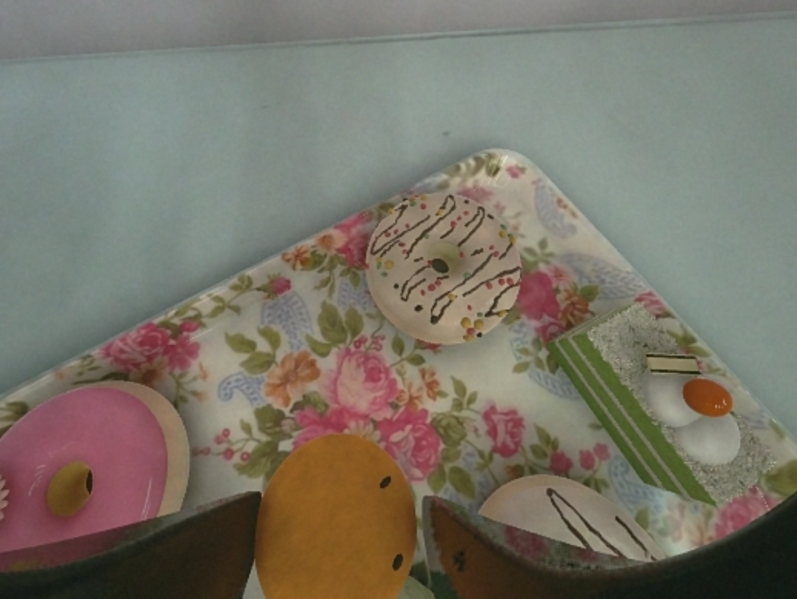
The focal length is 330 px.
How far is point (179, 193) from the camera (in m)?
0.190
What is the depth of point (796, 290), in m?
0.168
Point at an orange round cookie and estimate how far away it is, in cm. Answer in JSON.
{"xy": [340, 558], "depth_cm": 8.4}
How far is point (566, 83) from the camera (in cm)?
22.3
